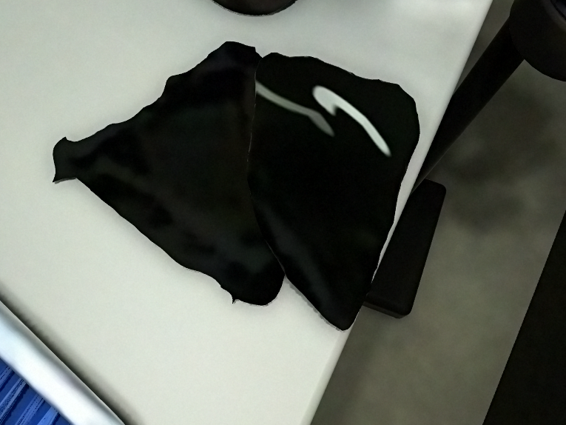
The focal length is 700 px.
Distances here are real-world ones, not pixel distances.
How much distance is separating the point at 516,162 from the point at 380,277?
37.6 cm

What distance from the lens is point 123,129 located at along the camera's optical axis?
341 millimetres

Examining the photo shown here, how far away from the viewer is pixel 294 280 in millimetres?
314

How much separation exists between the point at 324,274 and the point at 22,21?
204mm

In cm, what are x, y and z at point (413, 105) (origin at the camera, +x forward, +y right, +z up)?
(35.3, 6.6, 5.4)

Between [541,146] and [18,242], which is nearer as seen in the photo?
[18,242]

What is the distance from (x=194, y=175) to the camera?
33.3 centimetres

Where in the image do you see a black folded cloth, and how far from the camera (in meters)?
(319, 118), 0.325 meters

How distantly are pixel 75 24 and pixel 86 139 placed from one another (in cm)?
6.9

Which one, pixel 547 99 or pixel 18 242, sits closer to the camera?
pixel 18 242

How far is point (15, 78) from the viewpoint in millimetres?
352

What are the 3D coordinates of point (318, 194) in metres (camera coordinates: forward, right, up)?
(0.316, 0.016, 0.008)

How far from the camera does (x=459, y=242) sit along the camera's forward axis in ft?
4.14

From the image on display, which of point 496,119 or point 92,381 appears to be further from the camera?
point 496,119

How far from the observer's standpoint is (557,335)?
3.970 feet

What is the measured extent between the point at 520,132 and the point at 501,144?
4.9cm

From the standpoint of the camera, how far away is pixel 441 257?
125.2cm

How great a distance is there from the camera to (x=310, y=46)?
0.37m
